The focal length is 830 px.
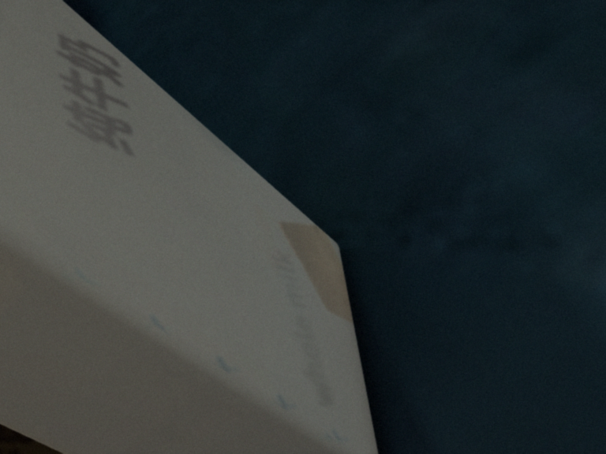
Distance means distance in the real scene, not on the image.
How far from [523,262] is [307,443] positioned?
0.186 feet

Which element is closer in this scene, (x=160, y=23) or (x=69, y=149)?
(x=69, y=149)

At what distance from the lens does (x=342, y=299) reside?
0.603 feet

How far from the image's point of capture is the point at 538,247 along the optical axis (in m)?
0.165

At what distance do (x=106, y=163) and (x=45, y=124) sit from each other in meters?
0.012

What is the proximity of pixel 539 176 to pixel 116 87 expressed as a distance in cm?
8.8

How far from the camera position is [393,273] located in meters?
0.186

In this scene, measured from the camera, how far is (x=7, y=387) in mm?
116

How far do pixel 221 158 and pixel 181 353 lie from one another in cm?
5.6

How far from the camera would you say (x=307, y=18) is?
0.273m

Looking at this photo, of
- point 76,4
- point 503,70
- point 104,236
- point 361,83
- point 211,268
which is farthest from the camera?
point 76,4

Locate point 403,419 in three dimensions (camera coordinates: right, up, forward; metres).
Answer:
(0.020, -0.038, 0.162)

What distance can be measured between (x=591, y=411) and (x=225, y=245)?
2.72 inches

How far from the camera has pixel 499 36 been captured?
0.207 m

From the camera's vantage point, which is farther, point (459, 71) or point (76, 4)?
point (76, 4)

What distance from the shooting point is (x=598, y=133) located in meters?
0.171

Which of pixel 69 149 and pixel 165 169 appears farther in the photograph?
pixel 165 169

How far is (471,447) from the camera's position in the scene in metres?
0.150

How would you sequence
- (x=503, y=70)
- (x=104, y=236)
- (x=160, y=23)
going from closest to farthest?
(x=104, y=236) < (x=503, y=70) < (x=160, y=23)

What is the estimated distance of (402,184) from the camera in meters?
0.200

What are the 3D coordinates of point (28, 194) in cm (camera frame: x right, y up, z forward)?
(-3.7, 0.4, 11.1)

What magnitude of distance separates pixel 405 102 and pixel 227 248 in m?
0.085

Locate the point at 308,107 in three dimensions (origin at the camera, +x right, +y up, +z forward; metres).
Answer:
(0.002, 0.035, 0.243)
